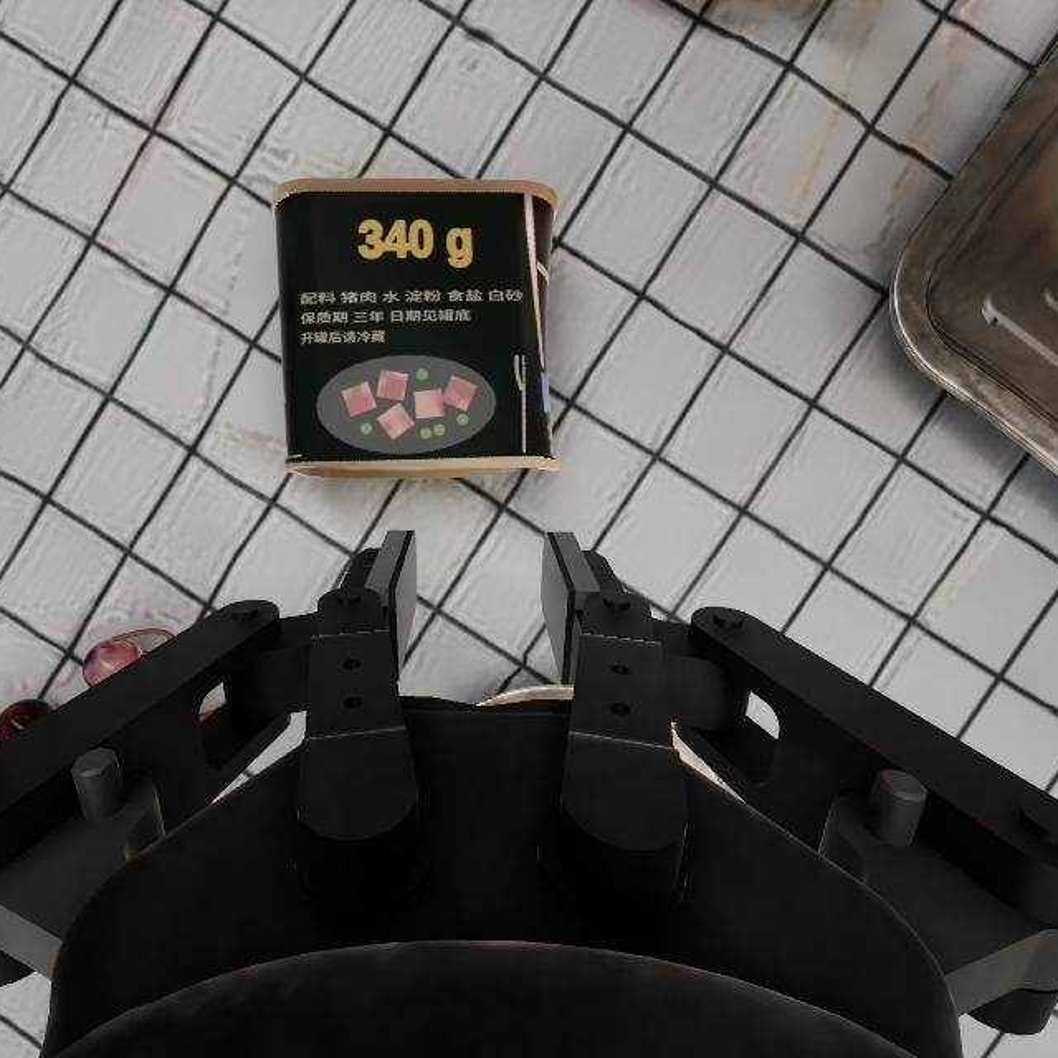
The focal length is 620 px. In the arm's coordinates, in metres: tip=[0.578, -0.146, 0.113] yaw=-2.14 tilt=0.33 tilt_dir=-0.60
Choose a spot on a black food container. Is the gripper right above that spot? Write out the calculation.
Black food container: pixel (384, 319)
Where the gripper would land: (474, 553)
Gap right in the picture ≈ -0.029 m
Gap up in the picture ≈ 0.074 m
Picture right, in the arm's axes = (cos(yaw), sin(yaw)) = (cos(-2.14), sin(-2.14)) = (-0.539, -0.842)
Picture up, in the arm's axes = (-sin(yaw), cos(yaw)) = (0.842, -0.539)
Move = gap right × picture right + gap up × picture up = -0.029 × (-0.539, -0.842) + 0.074 × (0.842, -0.539) = (0.078, -0.015) m
Target = tip + move = (0.578, -0.146) + (0.078, -0.015) = (0.656, -0.161) m
Length of the move = √(0.078² + (-0.015)²) = 0.079 m
Lined up (within 0.02 m)? 0.079 ≥ 0.02, so no
